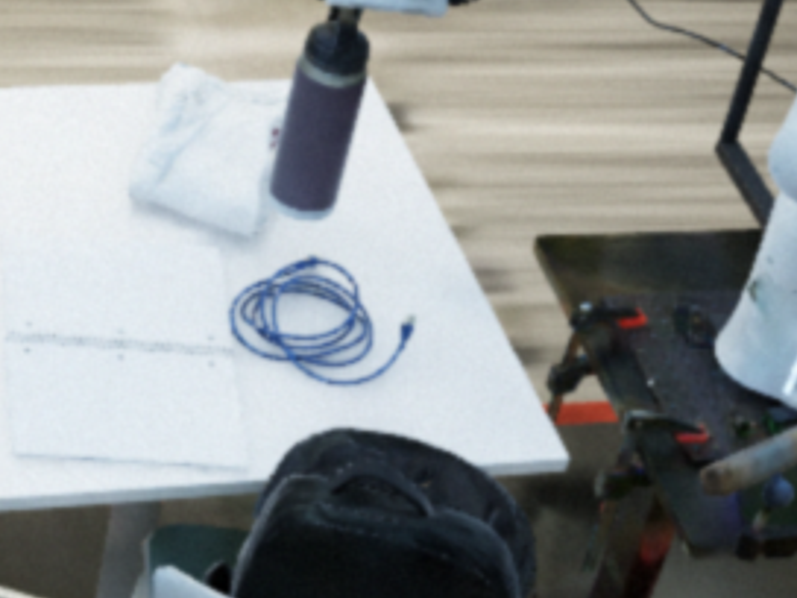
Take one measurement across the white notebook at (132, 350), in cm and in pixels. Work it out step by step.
True size: about 27.3 cm
Opposite edges: (5, 350), (233, 350)
Size in pixels = 233 - 5 = 228 px
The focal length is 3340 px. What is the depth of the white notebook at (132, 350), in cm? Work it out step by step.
Depth = focal length * true size / size in pixels = 3340 * 27.3 / 228 = 399.9 cm
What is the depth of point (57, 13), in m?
5.697
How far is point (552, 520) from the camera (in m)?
4.931
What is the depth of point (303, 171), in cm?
395.9
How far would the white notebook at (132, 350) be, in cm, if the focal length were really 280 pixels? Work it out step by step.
Depth = focal length * true size / size in pixels = 280 * 27.3 / 228 = 33.5 cm
